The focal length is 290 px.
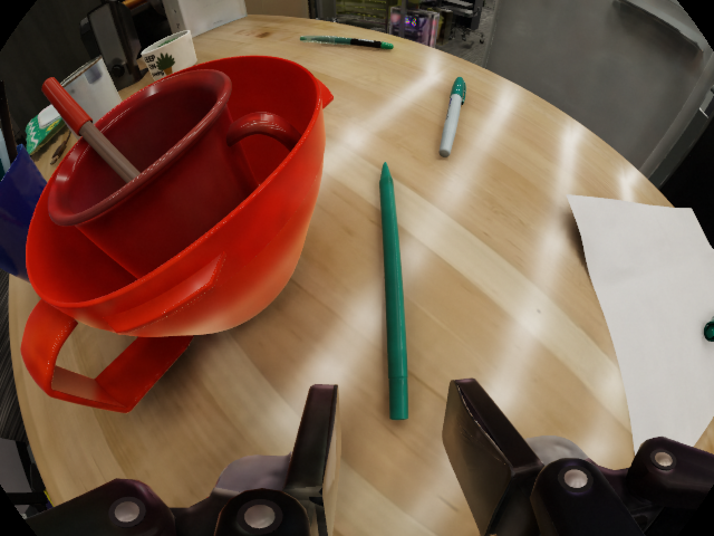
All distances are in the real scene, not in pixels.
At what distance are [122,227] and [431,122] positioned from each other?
0.722ft

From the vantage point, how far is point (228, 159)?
0.09 m

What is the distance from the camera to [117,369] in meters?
0.10

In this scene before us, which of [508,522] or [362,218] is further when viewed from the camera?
[362,218]

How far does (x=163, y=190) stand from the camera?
2.86 inches

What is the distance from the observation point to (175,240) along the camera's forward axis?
0.291ft

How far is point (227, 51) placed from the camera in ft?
1.06

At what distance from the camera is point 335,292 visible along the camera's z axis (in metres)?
0.14

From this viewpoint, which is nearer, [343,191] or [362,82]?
[343,191]

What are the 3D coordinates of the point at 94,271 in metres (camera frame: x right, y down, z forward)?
(-0.129, 0.002, 0.099)

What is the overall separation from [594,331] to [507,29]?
1.72 metres

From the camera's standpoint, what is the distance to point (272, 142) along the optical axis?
0.475ft

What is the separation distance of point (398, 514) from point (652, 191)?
1.227ft

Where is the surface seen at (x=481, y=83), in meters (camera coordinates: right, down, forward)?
(0.139, -0.206, 0.254)

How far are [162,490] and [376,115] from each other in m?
0.29

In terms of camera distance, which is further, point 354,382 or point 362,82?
point 362,82

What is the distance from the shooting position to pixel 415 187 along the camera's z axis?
0.17 metres
